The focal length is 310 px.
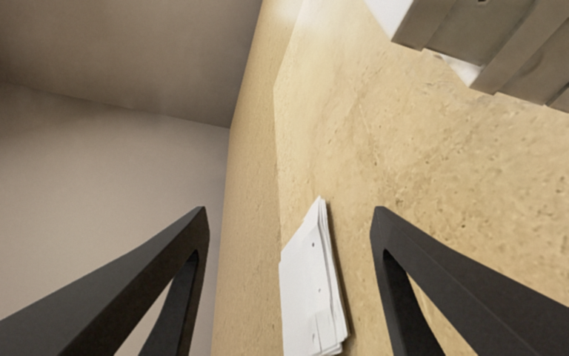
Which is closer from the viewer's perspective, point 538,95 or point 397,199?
point 538,95

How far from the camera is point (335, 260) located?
0.697 metres

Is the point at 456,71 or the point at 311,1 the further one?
the point at 311,1

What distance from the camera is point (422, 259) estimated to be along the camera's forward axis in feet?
0.232

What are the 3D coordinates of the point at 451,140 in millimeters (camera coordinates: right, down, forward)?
(236, -53, 435)

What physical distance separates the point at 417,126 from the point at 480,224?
19.8 cm

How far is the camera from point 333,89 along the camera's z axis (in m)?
0.886

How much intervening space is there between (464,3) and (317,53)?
945 millimetres

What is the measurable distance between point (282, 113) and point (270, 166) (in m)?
0.258

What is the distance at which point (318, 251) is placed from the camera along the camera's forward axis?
748 millimetres

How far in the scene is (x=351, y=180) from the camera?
0.694 metres

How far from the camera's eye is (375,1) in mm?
230

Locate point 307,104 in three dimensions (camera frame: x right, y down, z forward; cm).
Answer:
(8.0, -25.9, 109.3)

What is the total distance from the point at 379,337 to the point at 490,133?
361mm

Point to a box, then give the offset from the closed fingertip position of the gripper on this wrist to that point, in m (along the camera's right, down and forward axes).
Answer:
[547, 74], offset (0.194, -0.092, 0.121)

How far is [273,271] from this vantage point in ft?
3.780

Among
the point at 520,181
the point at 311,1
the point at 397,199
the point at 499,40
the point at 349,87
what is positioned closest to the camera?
the point at 499,40

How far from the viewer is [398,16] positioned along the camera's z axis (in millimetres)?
197
